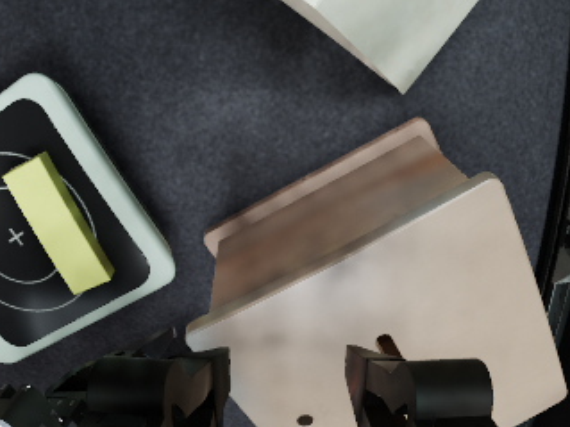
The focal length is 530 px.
1. Could you estimate how far point (x=183, y=120) is from the camera? In inches, please.
approx. 12 inches
2. Could you estimate how far the yellow block located at (x=50, y=192) is from the camera? In inches, please.
approx. 10 inches
3. Could you estimate how far point (x=77, y=175) is from the camera? In inches, please.
approx. 11 inches
4. Could you estimate how far point (x=424, y=122) is from the camera? In inches, please.
approx. 12 inches
5. Could you estimate how far point (x=209, y=336) is from the camera? In inches, please.
approx. 9 inches
6. Could you estimate how far point (x=304, y=256) is from the camera? In inches, please.
approx. 10 inches
7. Which would the camera see as farther away: point (x=95, y=43) or point (x=370, y=393)?
point (x=95, y=43)
